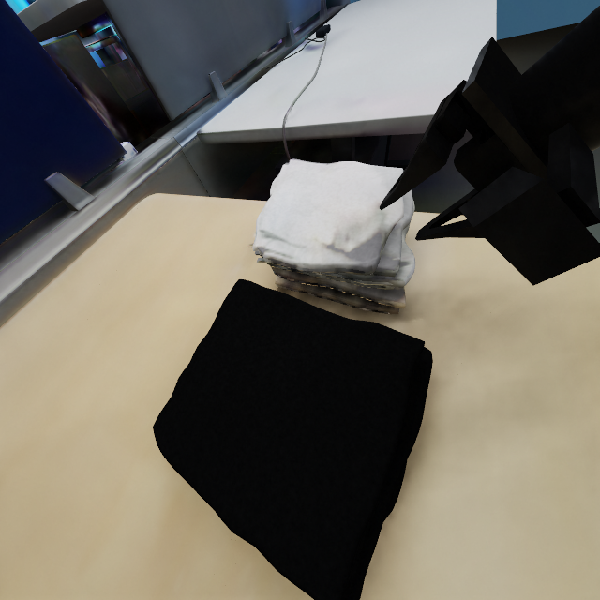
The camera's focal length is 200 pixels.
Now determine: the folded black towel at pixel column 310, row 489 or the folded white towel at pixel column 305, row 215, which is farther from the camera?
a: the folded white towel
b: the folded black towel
a
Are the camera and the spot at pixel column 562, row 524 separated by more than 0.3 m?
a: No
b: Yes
a
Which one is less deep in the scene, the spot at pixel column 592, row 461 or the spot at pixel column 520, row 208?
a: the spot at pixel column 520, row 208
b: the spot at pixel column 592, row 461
a
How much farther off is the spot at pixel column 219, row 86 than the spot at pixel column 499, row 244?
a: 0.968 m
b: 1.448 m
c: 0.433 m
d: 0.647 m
d
